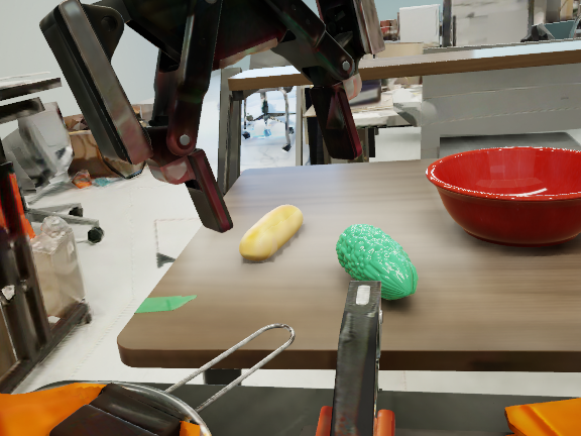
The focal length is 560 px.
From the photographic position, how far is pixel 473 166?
55.3 centimetres

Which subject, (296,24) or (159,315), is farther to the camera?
(159,315)

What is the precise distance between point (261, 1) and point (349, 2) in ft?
0.162

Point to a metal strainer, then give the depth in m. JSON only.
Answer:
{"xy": [159, 394], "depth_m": 0.239}

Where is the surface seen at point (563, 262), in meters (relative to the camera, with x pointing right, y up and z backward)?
(0.209, -0.034, -0.434)

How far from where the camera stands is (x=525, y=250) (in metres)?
0.460

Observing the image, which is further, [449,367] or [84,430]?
[449,367]

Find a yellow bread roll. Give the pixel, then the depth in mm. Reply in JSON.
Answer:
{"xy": [258, 234], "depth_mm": 480}

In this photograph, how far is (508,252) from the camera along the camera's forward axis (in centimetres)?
45.9

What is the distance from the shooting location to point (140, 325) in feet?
1.308

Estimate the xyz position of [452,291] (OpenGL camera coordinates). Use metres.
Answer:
(0.117, -0.053, -0.407)

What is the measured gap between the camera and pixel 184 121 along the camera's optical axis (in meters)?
0.221

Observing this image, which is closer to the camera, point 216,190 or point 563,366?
point 216,190

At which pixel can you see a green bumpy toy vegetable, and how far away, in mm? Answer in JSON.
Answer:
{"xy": [372, 262], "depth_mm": 388}

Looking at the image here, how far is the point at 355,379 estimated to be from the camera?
21.8cm

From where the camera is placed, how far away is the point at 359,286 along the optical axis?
10.73 inches

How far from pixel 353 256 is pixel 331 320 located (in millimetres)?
50

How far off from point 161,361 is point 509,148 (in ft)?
1.273

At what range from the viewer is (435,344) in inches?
13.62

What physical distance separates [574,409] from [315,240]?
0.317m
